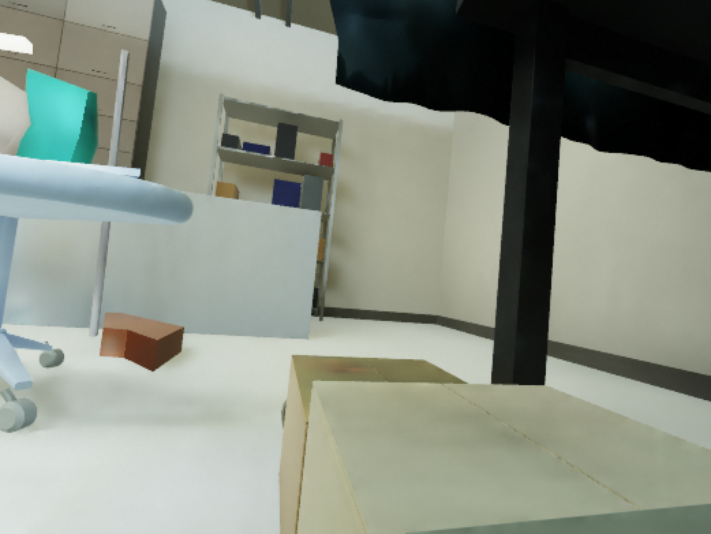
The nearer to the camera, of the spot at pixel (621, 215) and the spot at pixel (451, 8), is the spot at pixel (451, 8).
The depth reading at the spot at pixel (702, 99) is 55.0cm.
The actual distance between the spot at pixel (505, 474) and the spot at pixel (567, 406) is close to 16.9cm.
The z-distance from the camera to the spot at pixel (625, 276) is 181.7cm.
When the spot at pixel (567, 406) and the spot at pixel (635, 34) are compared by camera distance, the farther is the spot at pixel (635, 34).
